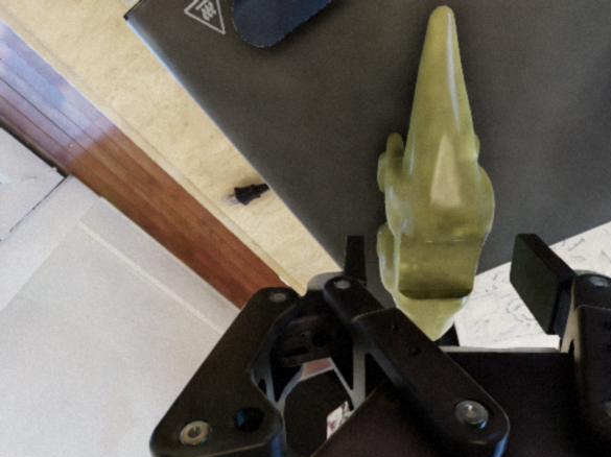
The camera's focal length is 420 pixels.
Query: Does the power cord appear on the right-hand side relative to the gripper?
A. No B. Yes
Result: A
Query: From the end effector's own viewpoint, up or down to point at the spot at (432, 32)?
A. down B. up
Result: B
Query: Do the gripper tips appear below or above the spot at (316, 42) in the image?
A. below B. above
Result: A
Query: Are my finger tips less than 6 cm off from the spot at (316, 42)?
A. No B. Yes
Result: A
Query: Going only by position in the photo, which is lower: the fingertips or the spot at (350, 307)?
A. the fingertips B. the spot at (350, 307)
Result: B
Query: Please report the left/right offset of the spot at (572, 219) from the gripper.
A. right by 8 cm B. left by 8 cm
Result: A
